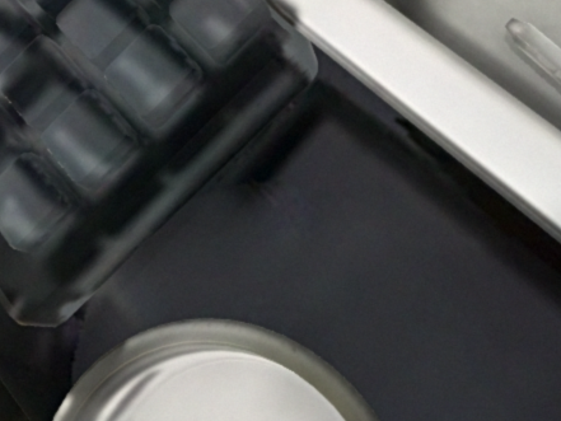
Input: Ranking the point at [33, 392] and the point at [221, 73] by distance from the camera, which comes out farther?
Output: The point at [33, 392].
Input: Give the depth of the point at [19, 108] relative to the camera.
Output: 120mm.
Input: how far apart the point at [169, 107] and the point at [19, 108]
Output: 34mm.
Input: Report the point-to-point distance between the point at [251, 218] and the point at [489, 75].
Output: 59mm.
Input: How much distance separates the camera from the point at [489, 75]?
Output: 112mm.
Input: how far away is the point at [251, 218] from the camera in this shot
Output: 126mm.
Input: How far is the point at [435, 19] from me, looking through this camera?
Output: 119mm.
